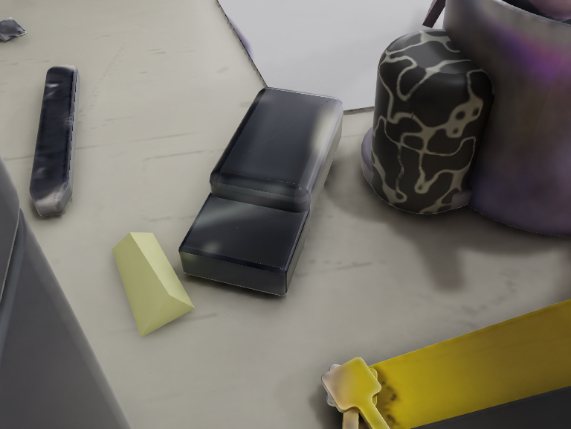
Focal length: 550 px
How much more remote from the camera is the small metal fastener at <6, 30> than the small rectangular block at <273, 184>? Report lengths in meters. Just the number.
0.146

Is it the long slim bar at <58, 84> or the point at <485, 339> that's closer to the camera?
point at <485, 339>

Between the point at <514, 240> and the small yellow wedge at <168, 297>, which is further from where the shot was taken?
point at <514, 240>

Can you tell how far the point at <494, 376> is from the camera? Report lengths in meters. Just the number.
0.181

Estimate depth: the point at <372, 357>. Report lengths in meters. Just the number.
0.197

